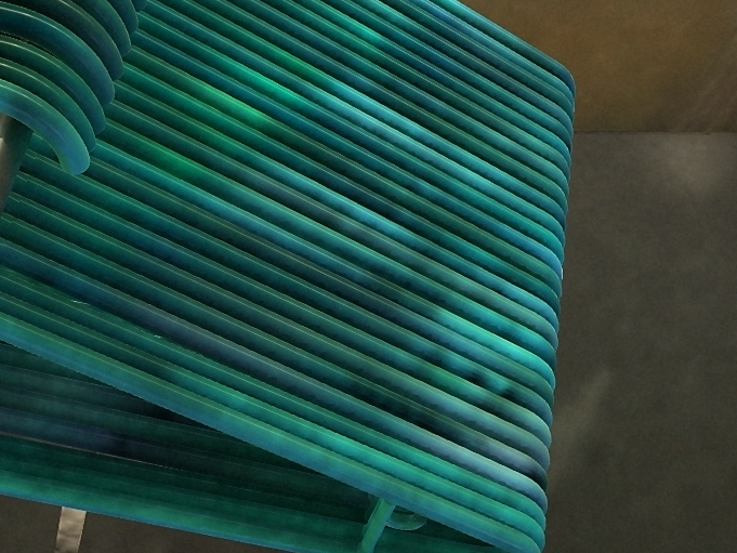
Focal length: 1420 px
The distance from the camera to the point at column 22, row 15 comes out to 36.5 cm.
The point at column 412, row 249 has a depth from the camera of 55.8 cm.
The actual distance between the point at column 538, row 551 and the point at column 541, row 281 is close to 11.6 cm.
